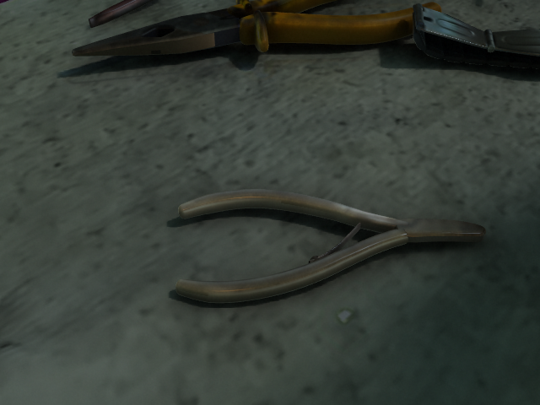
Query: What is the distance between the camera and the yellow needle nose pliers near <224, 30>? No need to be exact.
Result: That's 31 cm.
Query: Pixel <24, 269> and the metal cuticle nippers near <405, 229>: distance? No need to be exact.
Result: I get 12 cm.
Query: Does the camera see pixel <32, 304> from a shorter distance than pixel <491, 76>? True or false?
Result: true
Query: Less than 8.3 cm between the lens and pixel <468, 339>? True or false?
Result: false
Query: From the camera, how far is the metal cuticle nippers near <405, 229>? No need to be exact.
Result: The camera is 23 cm from the metal cuticle nippers near <405, 229>.
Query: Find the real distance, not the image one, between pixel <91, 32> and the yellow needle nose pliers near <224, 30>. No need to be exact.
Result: 7 cm
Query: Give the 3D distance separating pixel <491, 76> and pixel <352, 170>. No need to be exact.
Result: Roughly 9 cm in a straight line.
